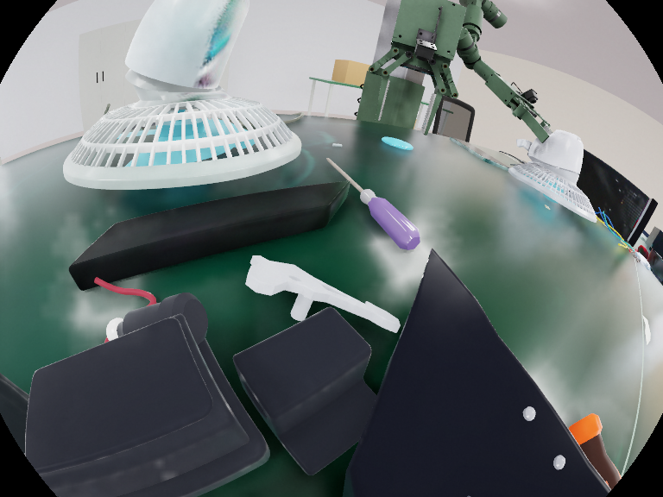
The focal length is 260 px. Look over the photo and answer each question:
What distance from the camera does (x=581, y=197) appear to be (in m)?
0.294

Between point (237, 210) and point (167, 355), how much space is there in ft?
0.323

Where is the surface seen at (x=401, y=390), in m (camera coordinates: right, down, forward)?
(0.019, 0.039, 0.060)

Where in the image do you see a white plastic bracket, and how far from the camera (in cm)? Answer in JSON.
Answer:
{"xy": [275, 281], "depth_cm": 8.3}

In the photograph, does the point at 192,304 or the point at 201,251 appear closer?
the point at 192,304

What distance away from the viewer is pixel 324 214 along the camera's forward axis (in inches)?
5.80

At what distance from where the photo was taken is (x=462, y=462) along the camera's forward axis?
0.136 feet

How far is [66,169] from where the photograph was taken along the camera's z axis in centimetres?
10.0

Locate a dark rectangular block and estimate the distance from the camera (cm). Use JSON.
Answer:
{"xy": [334, 415], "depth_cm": 6.7}

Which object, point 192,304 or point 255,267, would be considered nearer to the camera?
point 192,304

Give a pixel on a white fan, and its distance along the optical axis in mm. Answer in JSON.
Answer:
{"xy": [549, 163], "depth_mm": 338}

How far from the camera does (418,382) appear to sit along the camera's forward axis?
6.2cm

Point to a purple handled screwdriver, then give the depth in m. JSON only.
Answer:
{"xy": [411, 235], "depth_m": 0.144}

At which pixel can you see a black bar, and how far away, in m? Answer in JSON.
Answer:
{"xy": [146, 236], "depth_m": 0.098}

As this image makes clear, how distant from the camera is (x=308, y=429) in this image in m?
0.062

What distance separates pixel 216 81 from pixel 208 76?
0.056 feet

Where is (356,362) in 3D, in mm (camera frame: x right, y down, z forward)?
(7, 31, 64)

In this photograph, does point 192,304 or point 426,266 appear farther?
point 426,266

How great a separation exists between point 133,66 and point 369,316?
233 mm

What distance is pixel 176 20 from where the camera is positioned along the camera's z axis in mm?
100

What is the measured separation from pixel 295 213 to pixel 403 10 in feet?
1.131

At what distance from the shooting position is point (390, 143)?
0.357 m
